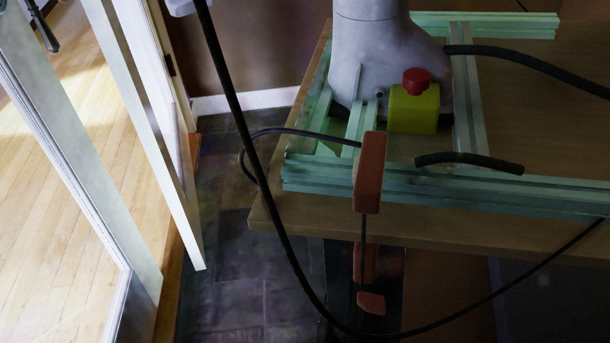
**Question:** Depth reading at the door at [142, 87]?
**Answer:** 95.1 centimetres.

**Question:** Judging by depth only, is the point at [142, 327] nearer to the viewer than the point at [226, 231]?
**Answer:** Yes.

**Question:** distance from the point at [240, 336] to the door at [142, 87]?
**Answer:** 72.5 centimetres.

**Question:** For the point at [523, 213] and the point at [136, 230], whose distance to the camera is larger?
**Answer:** The point at [136, 230].

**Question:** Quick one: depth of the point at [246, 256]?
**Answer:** 140.3 centimetres.

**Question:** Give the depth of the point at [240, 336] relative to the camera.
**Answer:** 120.5 centimetres.

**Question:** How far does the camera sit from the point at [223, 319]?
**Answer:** 124.6 centimetres.

